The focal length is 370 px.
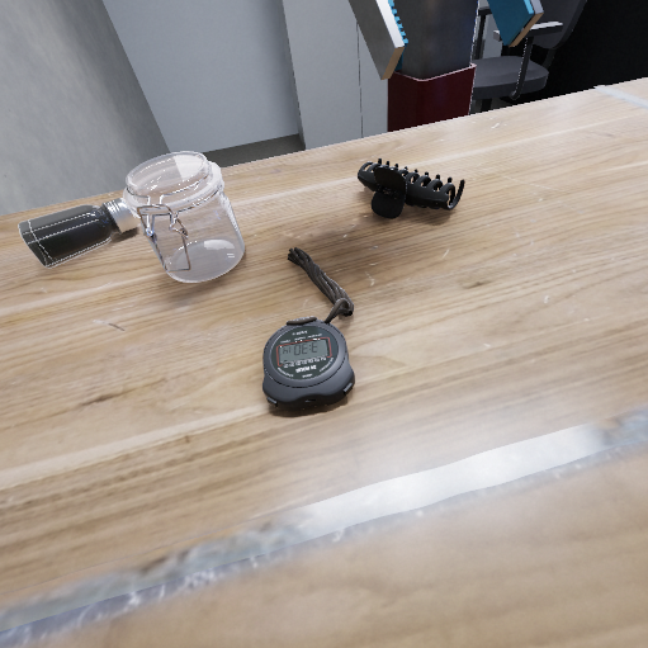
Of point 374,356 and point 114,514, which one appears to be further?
point 374,356

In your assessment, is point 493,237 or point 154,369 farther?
point 493,237

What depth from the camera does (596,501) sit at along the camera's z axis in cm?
17.8

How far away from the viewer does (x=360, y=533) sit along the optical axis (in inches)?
7.16

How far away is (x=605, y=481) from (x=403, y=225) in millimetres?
257

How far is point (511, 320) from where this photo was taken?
0.261 metres

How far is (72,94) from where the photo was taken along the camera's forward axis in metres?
1.584

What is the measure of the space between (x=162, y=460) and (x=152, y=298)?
0.161 metres

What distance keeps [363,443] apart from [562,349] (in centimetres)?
14.7

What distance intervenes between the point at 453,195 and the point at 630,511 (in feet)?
0.940

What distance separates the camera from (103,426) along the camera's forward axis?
0.801 feet

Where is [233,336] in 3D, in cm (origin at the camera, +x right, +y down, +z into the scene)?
(-7.0, 1.0, 28.5)

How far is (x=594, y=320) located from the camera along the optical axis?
25.2 cm

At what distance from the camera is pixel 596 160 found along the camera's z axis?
396 mm

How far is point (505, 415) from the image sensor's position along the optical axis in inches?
8.41

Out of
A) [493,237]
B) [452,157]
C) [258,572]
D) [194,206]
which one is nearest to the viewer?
[258,572]

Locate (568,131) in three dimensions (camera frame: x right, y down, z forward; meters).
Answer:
(0.305, -0.240, 0.452)
